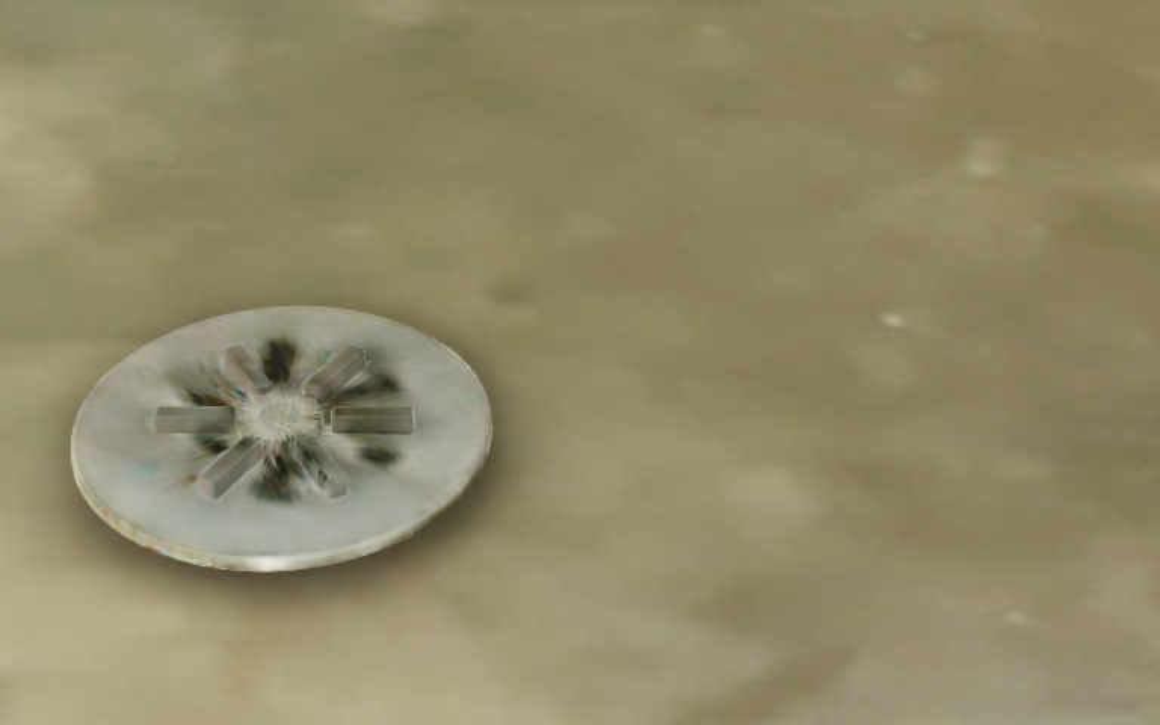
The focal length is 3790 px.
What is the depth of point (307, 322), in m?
0.547
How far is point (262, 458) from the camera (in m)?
0.521
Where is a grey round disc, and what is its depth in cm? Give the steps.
Position in the image: (236, 478)
Edges: (71, 438), (490, 438)
Apparent span = 490 - 71 = 419 px
Actual span ~ 5.8 cm
Depth = focal length * actual span / apparent span = 3790 * 5.8 / 419 = 52.5 cm
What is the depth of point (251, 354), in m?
0.541
